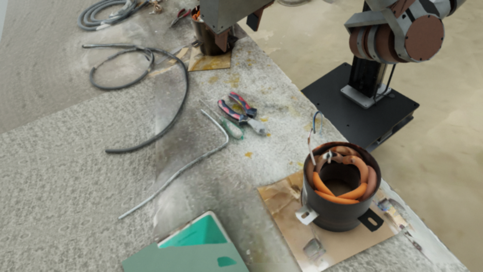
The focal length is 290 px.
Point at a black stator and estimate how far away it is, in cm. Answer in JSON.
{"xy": [328, 154], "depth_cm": 50.9}
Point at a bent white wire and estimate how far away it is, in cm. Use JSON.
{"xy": [201, 110], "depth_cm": 77.5}
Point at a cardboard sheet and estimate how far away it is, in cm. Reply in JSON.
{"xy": [197, 63], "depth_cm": 90.9}
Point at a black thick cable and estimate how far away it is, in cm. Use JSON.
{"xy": [183, 65], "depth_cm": 89.4}
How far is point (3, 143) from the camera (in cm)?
81.3
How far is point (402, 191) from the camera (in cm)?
154.2
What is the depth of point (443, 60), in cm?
209.7
